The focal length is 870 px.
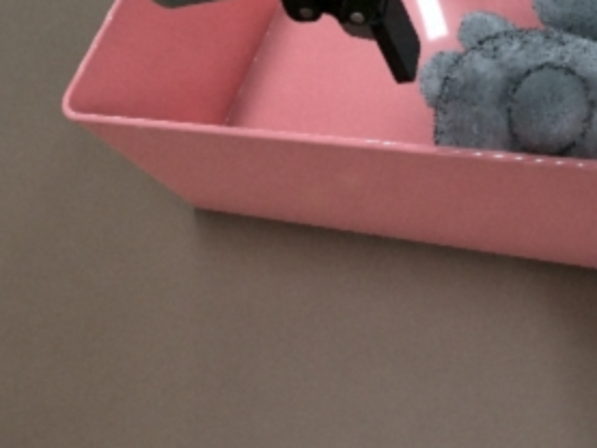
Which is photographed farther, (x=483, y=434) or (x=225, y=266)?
(x=225, y=266)

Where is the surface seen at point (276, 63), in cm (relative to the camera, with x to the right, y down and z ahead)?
(-1.2, -9.6, 52.6)

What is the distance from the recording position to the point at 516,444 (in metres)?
0.35

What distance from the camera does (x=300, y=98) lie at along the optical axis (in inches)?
19.76

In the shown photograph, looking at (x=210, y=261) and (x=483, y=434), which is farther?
(x=210, y=261)

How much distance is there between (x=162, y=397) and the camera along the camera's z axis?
44.7 cm

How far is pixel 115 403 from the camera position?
0.46 m

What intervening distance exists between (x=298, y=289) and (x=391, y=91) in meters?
0.12

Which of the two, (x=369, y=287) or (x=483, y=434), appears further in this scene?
(x=369, y=287)

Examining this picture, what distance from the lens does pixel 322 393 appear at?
40.7 cm

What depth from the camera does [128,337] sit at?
1.566ft

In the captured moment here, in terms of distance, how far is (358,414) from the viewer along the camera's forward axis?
0.39m

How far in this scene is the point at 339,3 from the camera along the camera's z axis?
1.069 feet

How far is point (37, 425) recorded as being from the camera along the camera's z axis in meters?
0.47

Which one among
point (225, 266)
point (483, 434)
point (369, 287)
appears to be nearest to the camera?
point (483, 434)

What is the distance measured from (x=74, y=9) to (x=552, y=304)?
437mm

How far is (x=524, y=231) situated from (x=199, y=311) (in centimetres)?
18.5

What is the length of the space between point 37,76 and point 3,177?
3.33 inches

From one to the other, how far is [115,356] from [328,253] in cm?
13.2

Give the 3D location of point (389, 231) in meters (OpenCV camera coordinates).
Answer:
(0.045, 0.004, 0.424)

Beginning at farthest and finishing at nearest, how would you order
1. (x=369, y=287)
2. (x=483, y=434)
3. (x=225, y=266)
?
(x=225, y=266), (x=369, y=287), (x=483, y=434)

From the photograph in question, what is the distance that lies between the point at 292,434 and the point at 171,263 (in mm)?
134

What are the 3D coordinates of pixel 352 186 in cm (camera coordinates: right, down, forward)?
(2.4, -1.6, 38.3)
